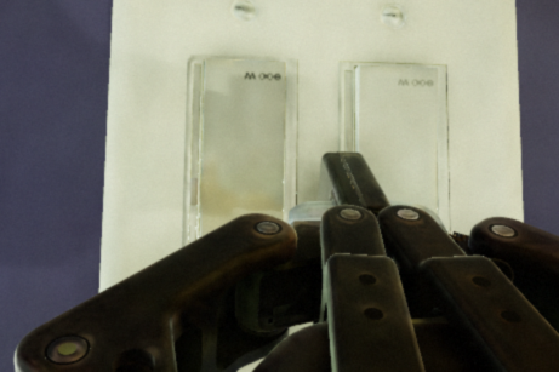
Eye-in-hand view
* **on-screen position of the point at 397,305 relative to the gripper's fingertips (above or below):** below
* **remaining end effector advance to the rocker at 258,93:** 0.017m
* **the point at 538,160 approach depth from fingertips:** 0.019m
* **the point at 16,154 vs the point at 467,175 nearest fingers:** the point at 467,175
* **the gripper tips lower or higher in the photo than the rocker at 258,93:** lower
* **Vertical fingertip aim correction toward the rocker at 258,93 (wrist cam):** up
